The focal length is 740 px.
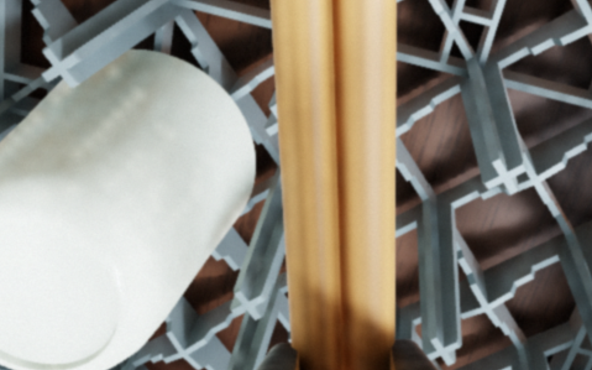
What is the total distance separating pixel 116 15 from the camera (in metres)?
0.212

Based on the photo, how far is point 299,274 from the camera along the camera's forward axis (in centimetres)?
8.2

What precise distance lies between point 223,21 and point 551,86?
0.117m

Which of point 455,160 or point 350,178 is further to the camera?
point 455,160

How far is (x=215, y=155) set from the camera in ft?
0.736

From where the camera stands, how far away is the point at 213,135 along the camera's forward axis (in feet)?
0.745

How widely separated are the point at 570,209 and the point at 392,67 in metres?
0.230

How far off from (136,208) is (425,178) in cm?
13.3

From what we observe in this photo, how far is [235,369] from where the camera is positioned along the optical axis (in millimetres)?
250

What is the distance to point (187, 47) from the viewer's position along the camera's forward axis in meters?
0.274

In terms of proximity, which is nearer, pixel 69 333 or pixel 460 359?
pixel 69 333

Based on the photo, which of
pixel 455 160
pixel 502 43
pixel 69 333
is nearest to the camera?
pixel 69 333

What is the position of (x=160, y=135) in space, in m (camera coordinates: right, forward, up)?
(-0.037, 0.207, 0.014)

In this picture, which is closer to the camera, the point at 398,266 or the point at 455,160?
the point at 455,160

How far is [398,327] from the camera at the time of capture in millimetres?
290

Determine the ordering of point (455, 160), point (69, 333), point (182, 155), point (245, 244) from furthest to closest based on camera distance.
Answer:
1. point (245, 244)
2. point (455, 160)
3. point (182, 155)
4. point (69, 333)

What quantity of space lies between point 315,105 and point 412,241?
0.229m

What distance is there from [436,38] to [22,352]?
164mm

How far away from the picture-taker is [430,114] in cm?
27.1

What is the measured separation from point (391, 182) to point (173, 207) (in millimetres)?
126

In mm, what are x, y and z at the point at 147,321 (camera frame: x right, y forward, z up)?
(-36, 186, -34)

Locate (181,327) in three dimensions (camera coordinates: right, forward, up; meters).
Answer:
(-0.046, 0.303, -0.057)

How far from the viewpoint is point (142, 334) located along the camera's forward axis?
188mm
